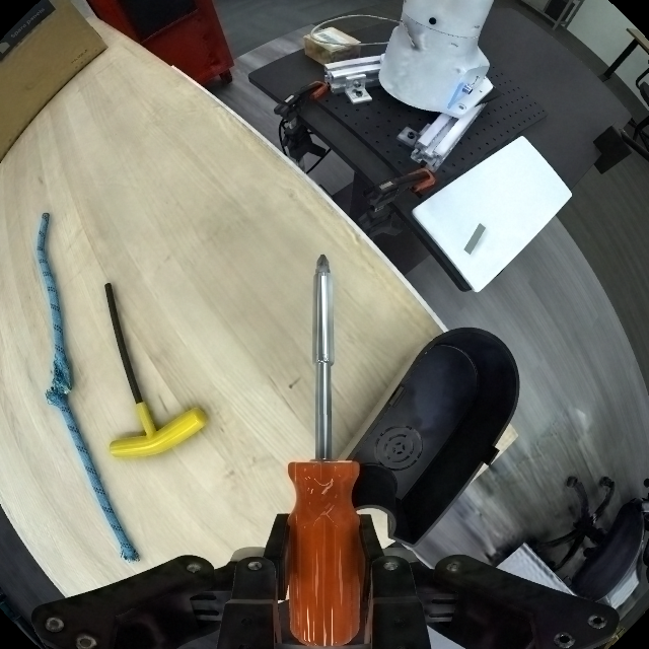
3D distance between the black bin at (467,368) and the orange screwdriver at (337,577): 21.6 cm
the spot at (145,251)–the white rectangular slab at (526,192) distance: 57.8 cm
spatial distance the spot at (249,479) to the blue rope at (99,489): 20.3 cm
the orange screwdriver at (337,577)-the blue rope at (99,489) closer to camera: the orange screwdriver
range to the yellow wrench at (159,440): 23.7 cm
depth to the white rectangular slab at (526,192): 39.7 cm
nearer item, the spot at (587,346) vs the spot at (145,251): the spot at (145,251)
